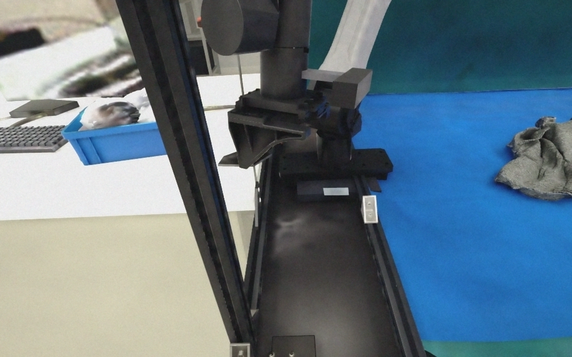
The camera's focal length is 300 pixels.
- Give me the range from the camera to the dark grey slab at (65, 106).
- approx. 0.978 meters
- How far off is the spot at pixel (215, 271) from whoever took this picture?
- approx. 0.221 meters
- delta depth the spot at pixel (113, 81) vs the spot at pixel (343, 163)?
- approx. 0.340 meters
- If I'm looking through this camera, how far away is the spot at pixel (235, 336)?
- approx. 0.273 meters
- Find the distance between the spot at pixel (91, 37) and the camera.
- approx. 0.793 meters
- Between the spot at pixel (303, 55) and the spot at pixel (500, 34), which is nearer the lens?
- the spot at pixel (303, 55)
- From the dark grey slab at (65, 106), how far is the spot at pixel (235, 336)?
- approx. 1.042 meters
